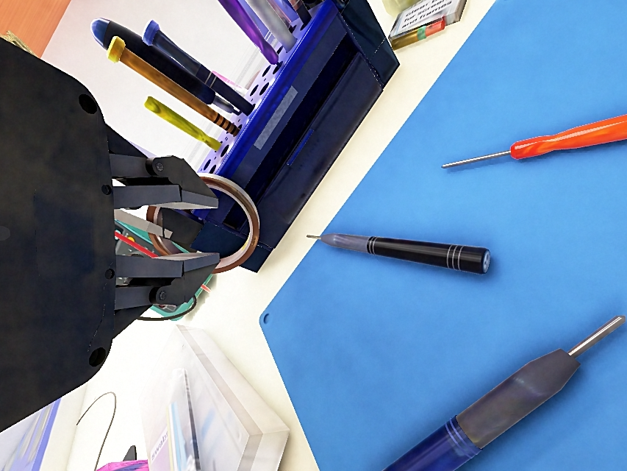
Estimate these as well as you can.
the surface at (425, 469) distance from the brown tape roll seen at (218, 184):
199 mm
the black precision screwdriver seen at (412, 248) range from camera:
140 mm
far object the small purple screwdriver seen at (267, 48) vs the blue precision screwdriver seen at (532, 377):
The small purple screwdriver
the surface at (365, 321) depth from viewpoint:
154 mm
the small orange-red screwdriver seen at (539, 146) z distance from camera:
124 mm
which nearer the surface at (251, 146) or the orange-brown precision screwdriver seen at (125, 55):
The orange-brown precision screwdriver seen at (125, 55)
Euclidean the small purple screwdriver seen at (267, 48)–the orange-brown precision screwdriver seen at (125, 55):
94 mm
camera-to-brown tape roll seen at (218, 184) distance:
188 mm
